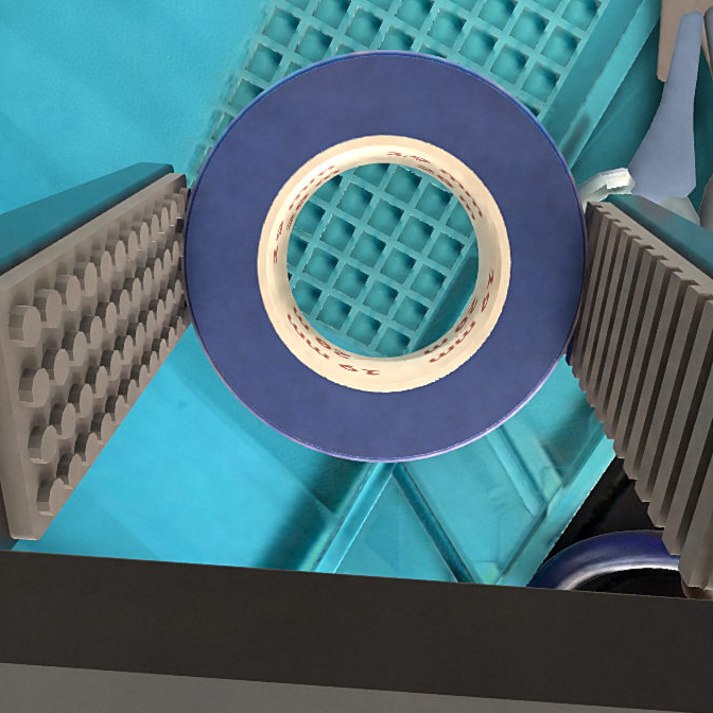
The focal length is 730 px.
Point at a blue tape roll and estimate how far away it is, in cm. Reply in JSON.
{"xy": [360, 97], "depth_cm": 9.3}
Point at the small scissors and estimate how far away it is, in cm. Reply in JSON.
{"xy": [689, 4], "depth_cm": 14.6}
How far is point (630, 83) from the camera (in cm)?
15.9
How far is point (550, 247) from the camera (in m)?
0.096
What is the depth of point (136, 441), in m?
0.177
